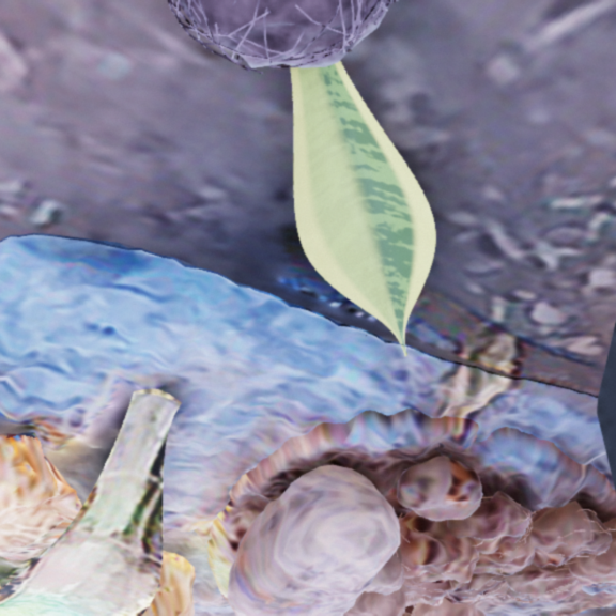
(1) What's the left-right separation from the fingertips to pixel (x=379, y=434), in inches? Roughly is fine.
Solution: 2 right
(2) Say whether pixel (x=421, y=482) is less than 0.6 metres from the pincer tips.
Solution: yep
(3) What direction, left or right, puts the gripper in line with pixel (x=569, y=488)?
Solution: right
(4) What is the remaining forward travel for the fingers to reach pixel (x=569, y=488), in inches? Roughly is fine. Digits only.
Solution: 7
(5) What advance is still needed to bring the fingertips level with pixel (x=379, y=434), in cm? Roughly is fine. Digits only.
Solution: 18
